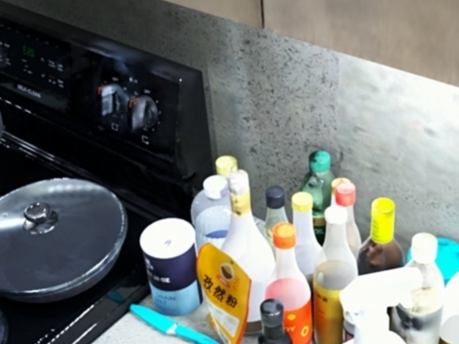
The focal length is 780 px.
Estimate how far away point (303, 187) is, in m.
1.22
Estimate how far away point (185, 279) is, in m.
1.23
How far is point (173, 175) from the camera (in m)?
1.32
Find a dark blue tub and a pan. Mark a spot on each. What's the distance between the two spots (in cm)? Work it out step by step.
Dark blue tub: pixel (178, 261), depth ≈ 120.0 cm
Pan: pixel (32, 299), depth ≈ 120.2 cm
Offset in the image plane ≈ 23.3 cm
Depth offset = 120.2 − 120.0 = 0.2 cm
Straight-line distance = √(offset in the image plane² + depth offset²) = √(23.3² + 0.2²) = 23.3 cm
